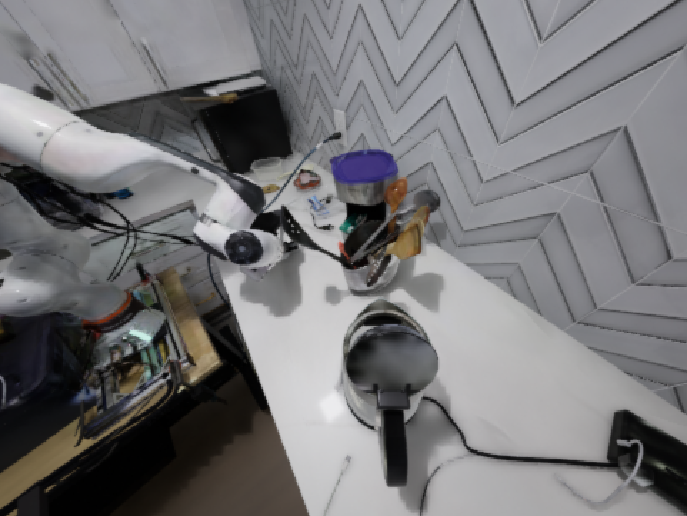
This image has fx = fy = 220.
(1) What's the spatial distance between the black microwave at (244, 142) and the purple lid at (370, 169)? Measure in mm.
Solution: approx. 817 mm
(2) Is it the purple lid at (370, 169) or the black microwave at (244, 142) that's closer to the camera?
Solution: the purple lid
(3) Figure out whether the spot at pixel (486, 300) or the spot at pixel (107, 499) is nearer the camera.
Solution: the spot at pixel (486, 300)
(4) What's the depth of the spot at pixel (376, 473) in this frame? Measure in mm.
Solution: approx. 394 mm
